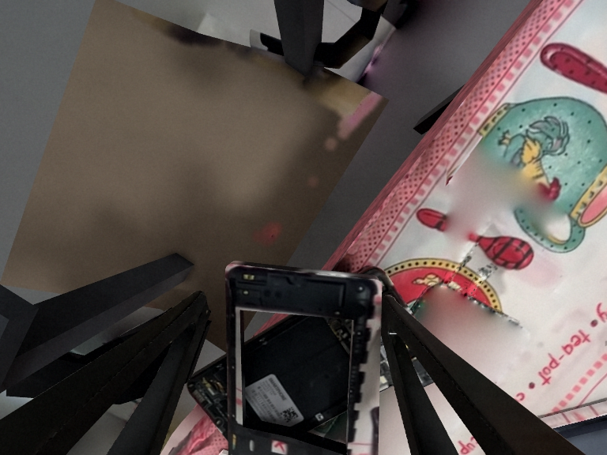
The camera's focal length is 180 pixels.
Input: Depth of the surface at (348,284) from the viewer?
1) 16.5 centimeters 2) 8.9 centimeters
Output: 2
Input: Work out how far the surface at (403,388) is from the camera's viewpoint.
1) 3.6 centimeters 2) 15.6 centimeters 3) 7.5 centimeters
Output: 3
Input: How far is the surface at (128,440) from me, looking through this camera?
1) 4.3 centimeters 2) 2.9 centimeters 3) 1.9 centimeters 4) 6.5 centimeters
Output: 4
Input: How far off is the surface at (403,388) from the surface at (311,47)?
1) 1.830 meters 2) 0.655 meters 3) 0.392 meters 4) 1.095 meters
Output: 3
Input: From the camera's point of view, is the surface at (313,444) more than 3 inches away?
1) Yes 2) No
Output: 1
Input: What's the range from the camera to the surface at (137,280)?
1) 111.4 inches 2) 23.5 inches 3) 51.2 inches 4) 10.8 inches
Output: 4
